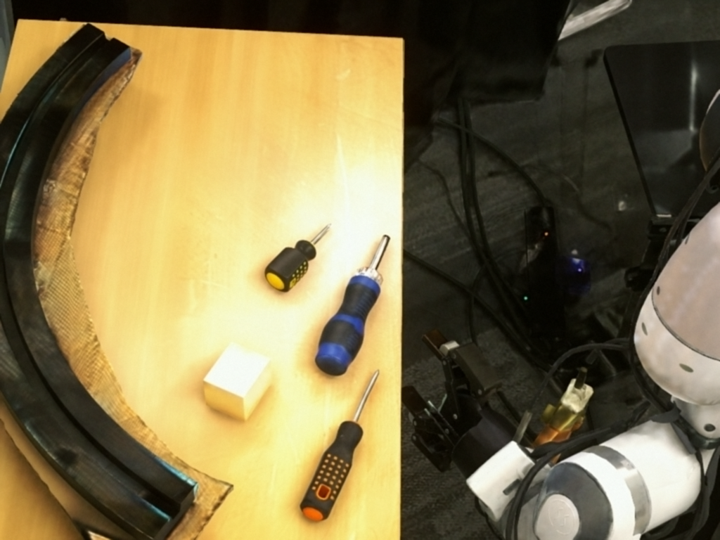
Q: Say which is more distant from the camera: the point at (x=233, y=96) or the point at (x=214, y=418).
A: point at (x=233, y=96)
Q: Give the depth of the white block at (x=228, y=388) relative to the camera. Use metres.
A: 1.39
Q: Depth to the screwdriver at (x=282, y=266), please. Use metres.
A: 1.50
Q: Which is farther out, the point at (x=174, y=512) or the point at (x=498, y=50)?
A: point at (x=498, y=50)
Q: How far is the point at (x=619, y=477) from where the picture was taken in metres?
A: 1.38
